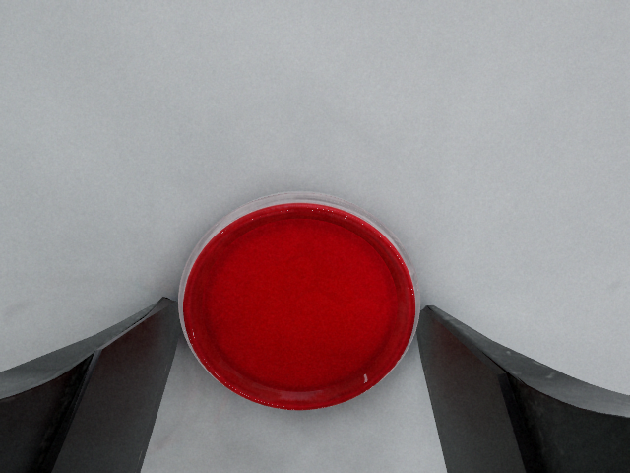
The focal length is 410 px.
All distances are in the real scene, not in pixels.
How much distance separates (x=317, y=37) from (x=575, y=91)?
83 mm

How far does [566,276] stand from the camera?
0.495 feet

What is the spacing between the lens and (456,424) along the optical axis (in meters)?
0.114

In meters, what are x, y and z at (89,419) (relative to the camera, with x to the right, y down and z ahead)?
(-0.049, 0.039, 0.088)

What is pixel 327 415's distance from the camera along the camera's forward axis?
16.9cm

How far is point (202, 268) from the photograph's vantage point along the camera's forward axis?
0.130 m

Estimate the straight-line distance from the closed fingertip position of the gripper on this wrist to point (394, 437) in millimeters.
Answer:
80

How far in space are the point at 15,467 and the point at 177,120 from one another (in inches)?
3.82

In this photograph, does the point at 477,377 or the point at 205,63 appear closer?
the point at 477,377

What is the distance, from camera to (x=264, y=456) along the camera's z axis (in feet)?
0.574

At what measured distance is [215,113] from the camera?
129 millimetres

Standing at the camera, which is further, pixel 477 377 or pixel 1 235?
pixel 1 235

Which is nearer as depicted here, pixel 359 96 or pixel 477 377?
pixel 477 377

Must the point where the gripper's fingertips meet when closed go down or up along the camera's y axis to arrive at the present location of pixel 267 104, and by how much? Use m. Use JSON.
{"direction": "up", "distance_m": 0.064}

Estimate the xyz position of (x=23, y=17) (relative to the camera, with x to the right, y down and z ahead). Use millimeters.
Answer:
(-85, -64, 119)

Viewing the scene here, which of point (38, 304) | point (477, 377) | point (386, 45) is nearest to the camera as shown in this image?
point (477, 377)

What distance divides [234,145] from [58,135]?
0.056m

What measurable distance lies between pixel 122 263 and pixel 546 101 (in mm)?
152

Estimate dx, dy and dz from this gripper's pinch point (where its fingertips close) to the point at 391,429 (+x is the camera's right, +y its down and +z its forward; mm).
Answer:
(38, 59, 28)

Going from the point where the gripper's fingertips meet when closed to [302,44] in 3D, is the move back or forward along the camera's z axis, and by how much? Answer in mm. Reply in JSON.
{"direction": "back", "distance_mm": 20}

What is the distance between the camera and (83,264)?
5.69 inches

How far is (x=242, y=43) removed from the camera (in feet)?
0.403

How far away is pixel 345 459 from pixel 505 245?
0.112 m

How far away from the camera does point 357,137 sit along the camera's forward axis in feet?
0.435

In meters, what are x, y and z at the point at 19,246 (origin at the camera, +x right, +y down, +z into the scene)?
(-0.103, 0.004, 0.142)

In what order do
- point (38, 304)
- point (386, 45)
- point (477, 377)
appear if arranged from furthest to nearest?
1. point (38, 304)
2. point (386, 45)
3. point (477, 377)

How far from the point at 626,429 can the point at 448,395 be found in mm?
65
